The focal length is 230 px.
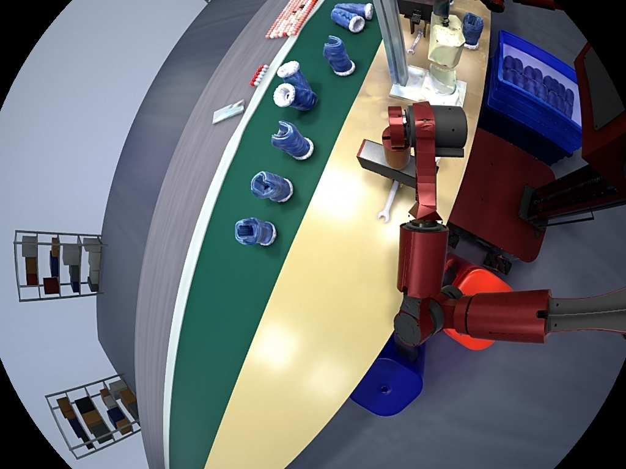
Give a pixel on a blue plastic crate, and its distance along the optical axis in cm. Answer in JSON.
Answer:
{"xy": [524, 109], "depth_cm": 73.3}

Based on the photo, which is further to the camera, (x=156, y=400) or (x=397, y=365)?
(x=156, y=400)

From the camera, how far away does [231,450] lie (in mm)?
769

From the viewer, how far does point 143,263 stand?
993mm

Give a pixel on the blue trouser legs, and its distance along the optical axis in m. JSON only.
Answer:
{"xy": [305, 102], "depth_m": 0.625}

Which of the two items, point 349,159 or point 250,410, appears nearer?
point 349,159

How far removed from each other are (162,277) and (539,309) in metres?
1.24

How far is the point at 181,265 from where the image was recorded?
0.86 metres

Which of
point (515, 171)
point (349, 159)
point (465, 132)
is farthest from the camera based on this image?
point (515, 171)

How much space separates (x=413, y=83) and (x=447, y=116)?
472mm

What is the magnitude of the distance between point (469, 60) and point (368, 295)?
33.01 inches

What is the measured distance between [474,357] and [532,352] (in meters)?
0.50

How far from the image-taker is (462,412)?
1.08 meters

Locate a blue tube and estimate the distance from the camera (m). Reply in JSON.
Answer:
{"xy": [337, 51], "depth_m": 0.534}

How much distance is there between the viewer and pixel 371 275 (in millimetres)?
596

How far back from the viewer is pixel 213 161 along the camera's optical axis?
822mm

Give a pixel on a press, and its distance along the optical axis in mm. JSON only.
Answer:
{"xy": [392, 37], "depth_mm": 382}

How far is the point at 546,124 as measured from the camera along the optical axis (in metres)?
0.69

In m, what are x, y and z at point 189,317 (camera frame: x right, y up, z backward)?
(-0.529, -0.354, -0.850)

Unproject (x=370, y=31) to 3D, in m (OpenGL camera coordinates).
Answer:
(0.218, 0.767, -0.618)

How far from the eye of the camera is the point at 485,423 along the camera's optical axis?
0.99 m
